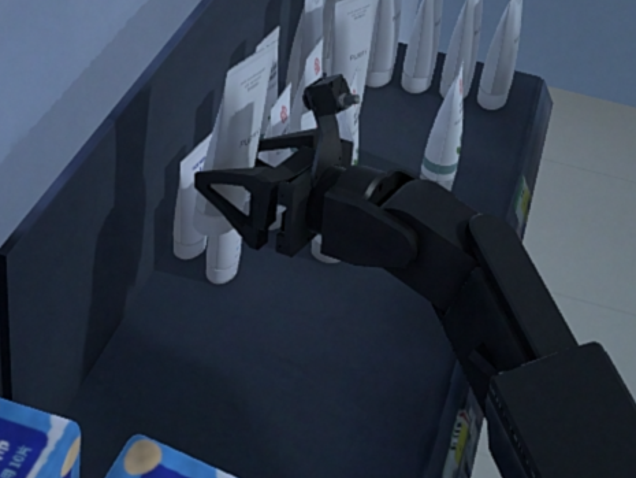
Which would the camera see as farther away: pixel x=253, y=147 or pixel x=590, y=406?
pixel x=253, y=147
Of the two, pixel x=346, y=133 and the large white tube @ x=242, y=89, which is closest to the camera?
large white tube @ x=242, y=89
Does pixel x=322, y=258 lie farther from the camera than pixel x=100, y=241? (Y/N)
Y
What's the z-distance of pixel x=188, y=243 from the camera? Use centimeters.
120.4
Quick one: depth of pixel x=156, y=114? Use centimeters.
108.0
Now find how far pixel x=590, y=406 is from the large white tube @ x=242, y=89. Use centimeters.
36.8
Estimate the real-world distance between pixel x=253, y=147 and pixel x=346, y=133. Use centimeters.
18.3
